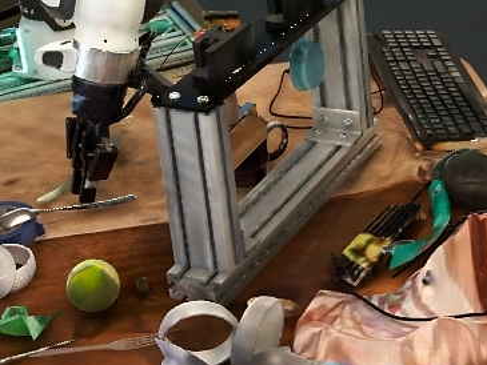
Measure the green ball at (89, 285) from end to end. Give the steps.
True size ≈ 6.4 cm
Edges: (66, 285), (119, 285)
Size in pixels = 119 - 66 = 53 px
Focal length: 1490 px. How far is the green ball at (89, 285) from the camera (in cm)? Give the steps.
Depth = focal length * true size / size in pixels = 1490 * 6.4 / 53 = 179.9 cm
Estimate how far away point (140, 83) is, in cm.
204.4
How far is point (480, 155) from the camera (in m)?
2.081
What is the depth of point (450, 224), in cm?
197.9
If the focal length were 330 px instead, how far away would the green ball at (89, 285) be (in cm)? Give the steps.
Depth = focal length * true size / size in pixels = 330 * 6.4 / 53 = 39.8 cm
